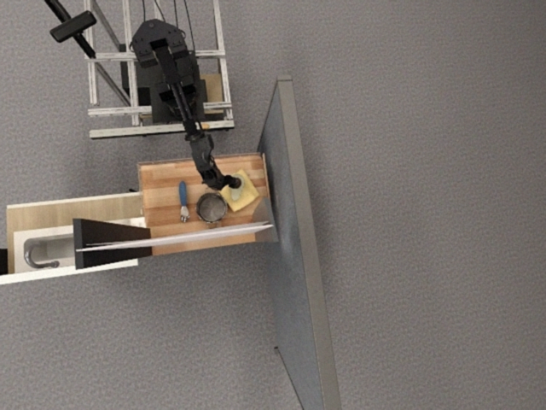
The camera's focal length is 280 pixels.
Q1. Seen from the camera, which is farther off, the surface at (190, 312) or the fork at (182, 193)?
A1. surface at (190, 312)

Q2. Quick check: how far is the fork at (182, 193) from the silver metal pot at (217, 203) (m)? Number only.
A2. 0.12

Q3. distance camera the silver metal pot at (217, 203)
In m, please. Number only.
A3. 0.91

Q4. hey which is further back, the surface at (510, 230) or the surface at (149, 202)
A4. surface at (510, 230)

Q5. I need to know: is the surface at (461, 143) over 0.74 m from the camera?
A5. Yes

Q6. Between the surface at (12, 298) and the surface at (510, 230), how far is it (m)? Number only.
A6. 2.80

